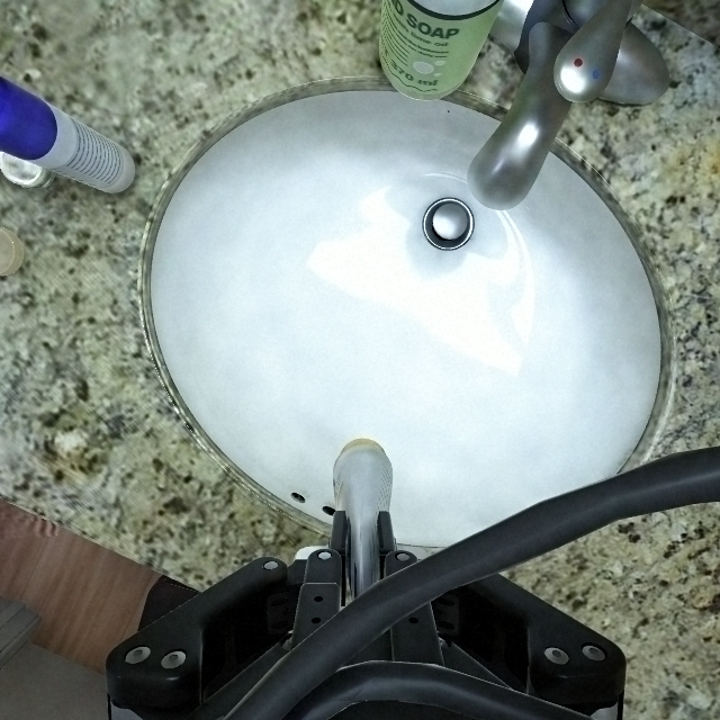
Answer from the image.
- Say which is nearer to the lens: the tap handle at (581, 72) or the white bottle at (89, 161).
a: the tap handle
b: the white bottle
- a: the tap handle
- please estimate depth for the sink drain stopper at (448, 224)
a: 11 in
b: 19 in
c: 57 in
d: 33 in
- b: 19 in
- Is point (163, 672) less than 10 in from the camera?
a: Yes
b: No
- a: Yes
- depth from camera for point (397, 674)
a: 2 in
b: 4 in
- a: 2 in
